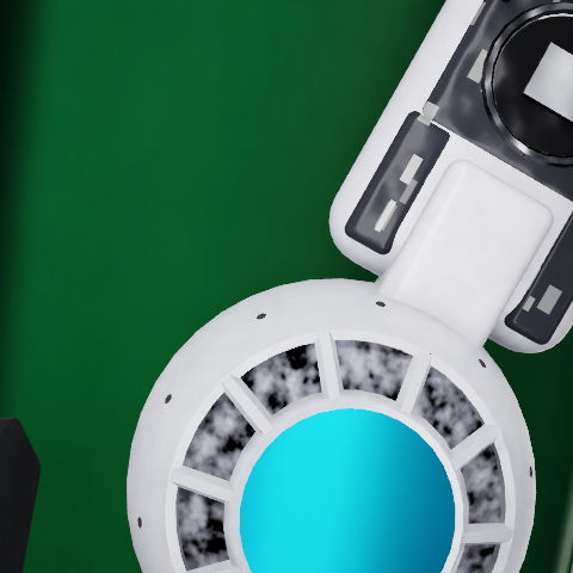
How far sideways must you move the gripper to be aligned with the surface at (402, 85)? Report lengths in mm.
right by 11 millimetres
If we only count the gripper's forward direction, how far is the surface at (402, 85) from the fingertips?
A: 60 millimetres
B: 38 millimetres
B
